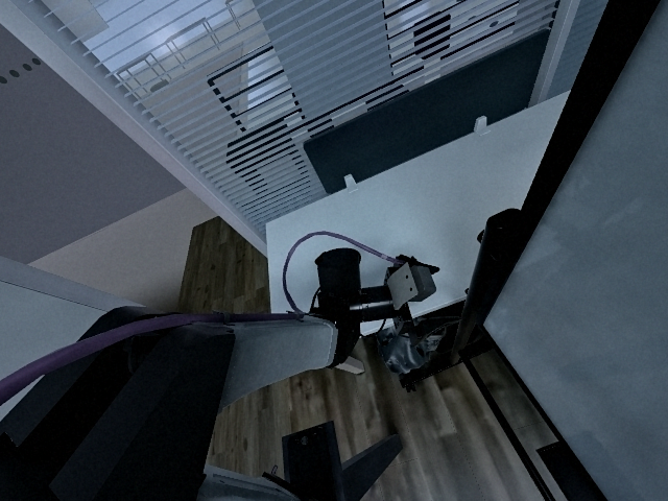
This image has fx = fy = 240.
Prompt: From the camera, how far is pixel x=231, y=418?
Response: 142.4 centimeters.

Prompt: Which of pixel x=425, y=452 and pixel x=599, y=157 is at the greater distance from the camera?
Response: Pixel x=425, y=452.

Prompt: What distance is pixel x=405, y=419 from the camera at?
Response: 111.4 centimeters.

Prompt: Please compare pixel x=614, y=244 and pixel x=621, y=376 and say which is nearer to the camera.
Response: Pixel x=614, y=244.

